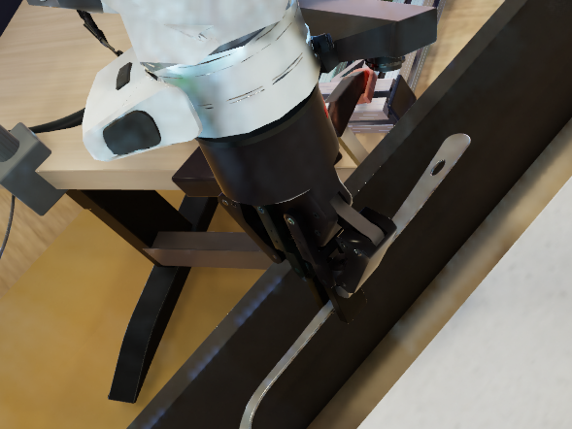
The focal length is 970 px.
What's the depth to the spot at pixel [93, 240]? A rough figure will do.
Answer: 8 ft
closest to cam between the spot at pixel [68, 73] and the spot at pixel [403, 208]?
Answer: The spot at pixel [403, 208]
From where the camera stands, is the spot at pixel [17, 184] or the spot at pixel [67, 252] closer?
Answer: The spot at pixel [17, 184]
How far is the spot at pixel [403, 208] located from the spot at pixel [93, 240]? A rough figure will do.
Answer: 6 ft
Give an estimate of the distance between the spot at pixel [68, 73] and the spot at pixel [67, 252]. A rough figure will do.
Answer: 4 ft
So how far away from us is the spot at pixel [185, 337] in this picture? A rough figure will do.
Answer: 7 ft
